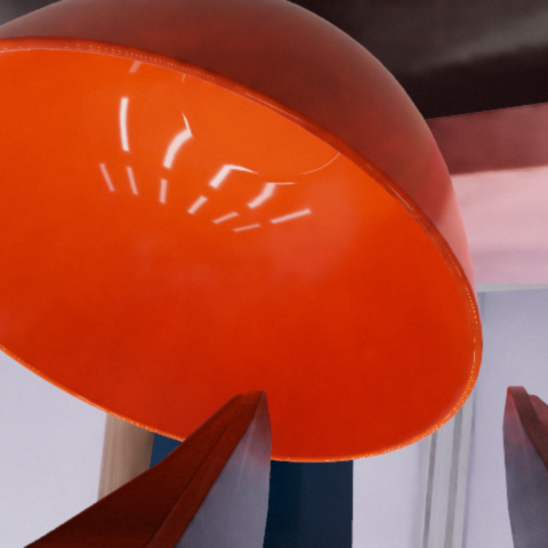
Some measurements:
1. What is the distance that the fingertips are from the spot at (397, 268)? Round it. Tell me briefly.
It measures 6 cm.
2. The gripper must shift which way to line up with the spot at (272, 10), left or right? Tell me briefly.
Looks like left.
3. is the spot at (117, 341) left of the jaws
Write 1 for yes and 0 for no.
1
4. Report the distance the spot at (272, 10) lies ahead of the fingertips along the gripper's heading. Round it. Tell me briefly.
4 cm more.
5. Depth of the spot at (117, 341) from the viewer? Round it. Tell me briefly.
That's 21 cm.
